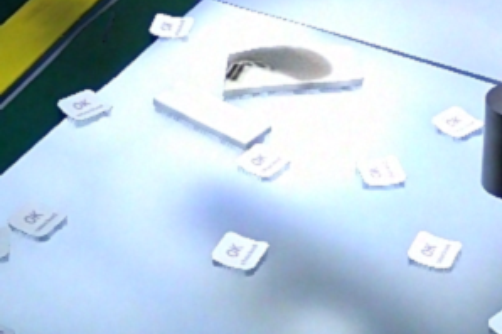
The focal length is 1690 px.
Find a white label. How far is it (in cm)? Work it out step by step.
Pixel: (447, 252)
Endpoints: (412, 244), (456, 257)
Span in pixels = √((456 - 412)² + (257 - 244)²) = 46 px
Physical span ≈ 2.1 cm
Distance from the camera = focal length · physical span / span in pixels = 1690 · 2.1 / 46 = 77.2 cm
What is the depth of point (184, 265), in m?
0.74
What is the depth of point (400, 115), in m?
0.85
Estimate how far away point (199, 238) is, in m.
0.75
